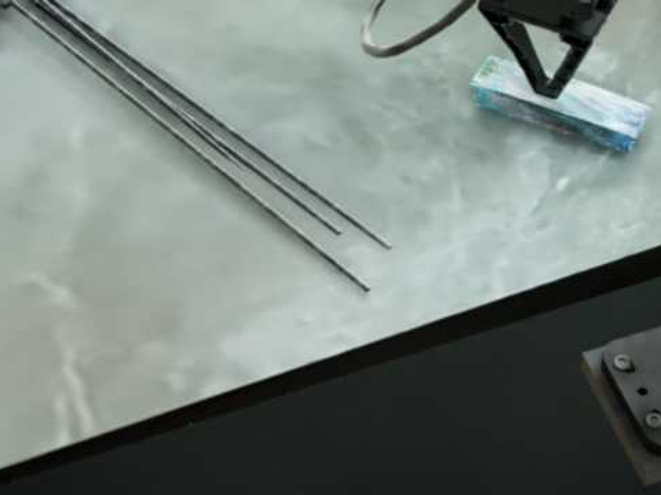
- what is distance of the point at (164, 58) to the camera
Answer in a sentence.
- The depth is 1.24 m.
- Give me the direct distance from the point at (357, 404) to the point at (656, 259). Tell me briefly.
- Somewhere around 0.91 m.
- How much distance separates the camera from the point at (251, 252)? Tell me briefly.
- About 1.14 m.
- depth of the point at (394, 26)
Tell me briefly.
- 1.25 m or so.
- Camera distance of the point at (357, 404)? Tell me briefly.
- Looks like 2.02 m.
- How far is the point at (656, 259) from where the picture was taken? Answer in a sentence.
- It's roughly 1.14 m from the lens.
